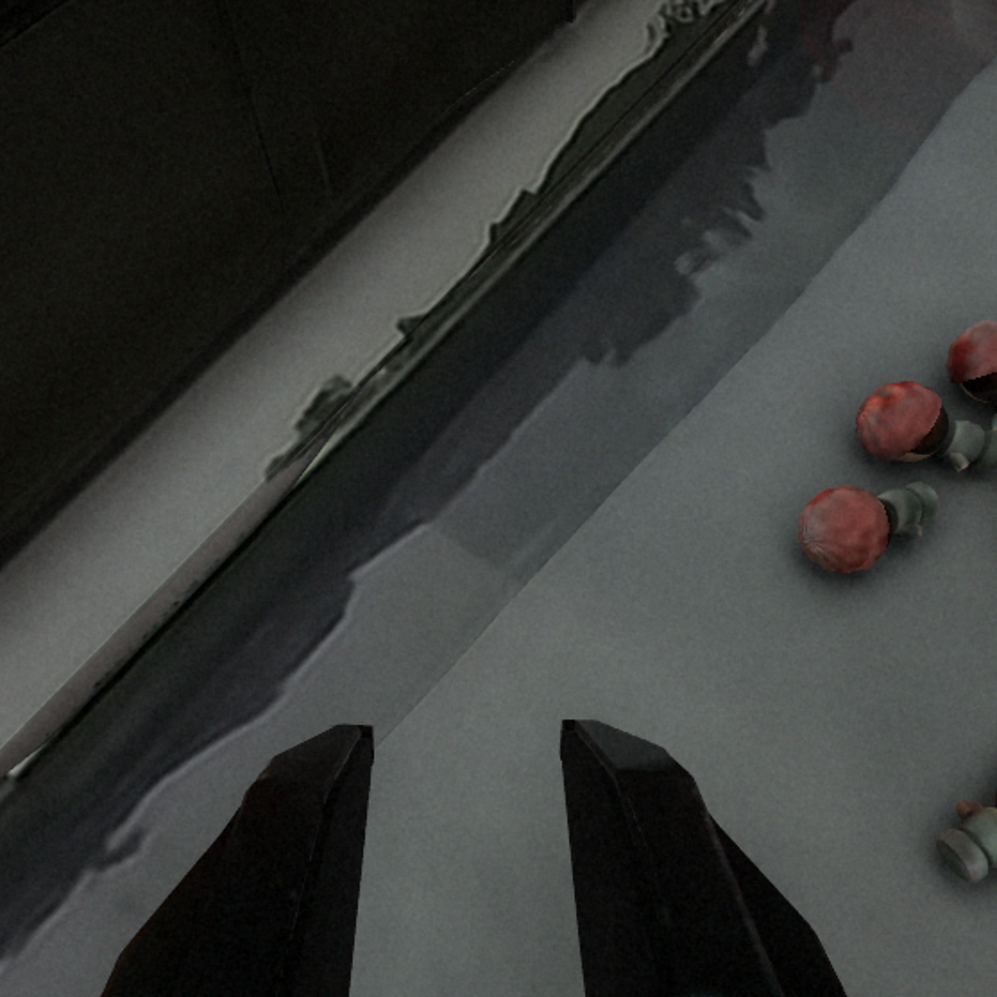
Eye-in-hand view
> how far till the fingertips are even with the surface at (446, 688)
I need it in centimeters. Answer in a sentence.
That'd be 6.9 cm.
> The surface at (877, 33): still ahead of the fingertips after they advance 20 cm in the direction they face? True or false?
true
> Is the surface at (877, 33) on the left or right of the gripper as seen in the photo? Tell me briefly.
Right!
> image from the wrist: is it up or down to get on the surface at (877, 33)
Answer in a sentence.
The gripper should go up.
